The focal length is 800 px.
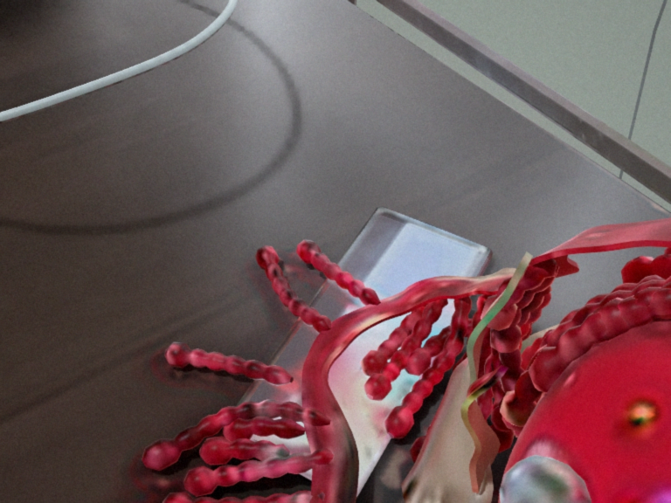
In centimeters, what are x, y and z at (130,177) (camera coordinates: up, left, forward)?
(2.2, 6.2, 24.1)

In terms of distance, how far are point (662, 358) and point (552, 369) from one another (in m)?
0.017

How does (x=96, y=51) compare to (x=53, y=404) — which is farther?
(x=96, y=51)

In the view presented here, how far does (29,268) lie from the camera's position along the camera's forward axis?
0.213 m

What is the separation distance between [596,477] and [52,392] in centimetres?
13.1

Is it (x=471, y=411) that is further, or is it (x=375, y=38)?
(x=375, y=38)

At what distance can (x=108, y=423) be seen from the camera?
0.179 metres

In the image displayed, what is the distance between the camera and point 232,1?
232 millimetres

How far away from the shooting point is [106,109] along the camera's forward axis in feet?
0.873

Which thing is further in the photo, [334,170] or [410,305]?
[334,170]

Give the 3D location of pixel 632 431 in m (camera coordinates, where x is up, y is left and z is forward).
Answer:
(-0.022, -0.036, 0.097)

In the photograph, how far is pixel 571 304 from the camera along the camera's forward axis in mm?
211

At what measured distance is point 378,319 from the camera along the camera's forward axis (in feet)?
0.629

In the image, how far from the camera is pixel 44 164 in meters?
0.244

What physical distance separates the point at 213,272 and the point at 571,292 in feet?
0.317

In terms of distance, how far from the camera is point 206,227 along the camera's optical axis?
8.93 inches

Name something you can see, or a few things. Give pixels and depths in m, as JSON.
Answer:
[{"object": "thin white cord", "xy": [53, 99], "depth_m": 0.190}]
